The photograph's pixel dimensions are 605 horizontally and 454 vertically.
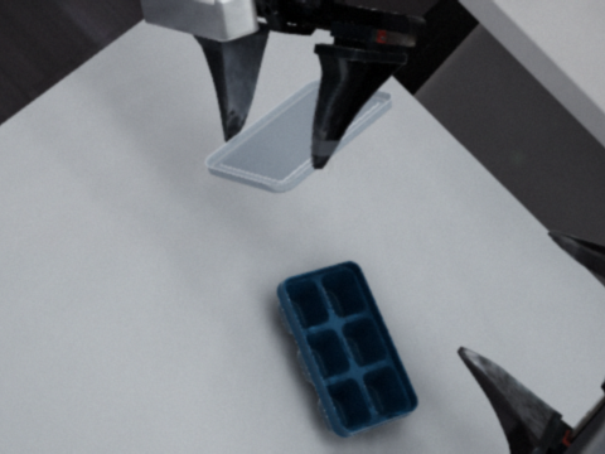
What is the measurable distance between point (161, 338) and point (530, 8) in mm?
380

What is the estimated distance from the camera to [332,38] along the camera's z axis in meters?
0.954

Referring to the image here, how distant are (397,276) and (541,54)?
7.98 inches

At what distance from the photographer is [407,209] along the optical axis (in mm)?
913

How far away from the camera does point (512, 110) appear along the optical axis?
1.211 metres

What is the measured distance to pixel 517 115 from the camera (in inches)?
47.69

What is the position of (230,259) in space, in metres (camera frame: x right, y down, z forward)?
(-0.050, 0.022, 0.837)

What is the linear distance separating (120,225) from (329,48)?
0.221 meters

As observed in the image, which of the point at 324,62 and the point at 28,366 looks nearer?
the point at 324,62

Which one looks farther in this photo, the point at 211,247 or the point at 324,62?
the point at 211,247

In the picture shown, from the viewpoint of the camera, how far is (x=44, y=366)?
755 mm

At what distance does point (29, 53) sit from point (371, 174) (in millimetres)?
801

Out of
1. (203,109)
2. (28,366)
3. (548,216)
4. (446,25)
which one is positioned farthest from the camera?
(446,25)

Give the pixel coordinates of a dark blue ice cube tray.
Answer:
(324, 324)

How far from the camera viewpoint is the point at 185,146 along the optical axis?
0.861m

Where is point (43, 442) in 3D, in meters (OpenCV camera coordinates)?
(-0.156, 0.130, 0.735)

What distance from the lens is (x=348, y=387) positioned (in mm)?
813

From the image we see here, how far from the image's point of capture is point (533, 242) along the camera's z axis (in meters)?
0.947
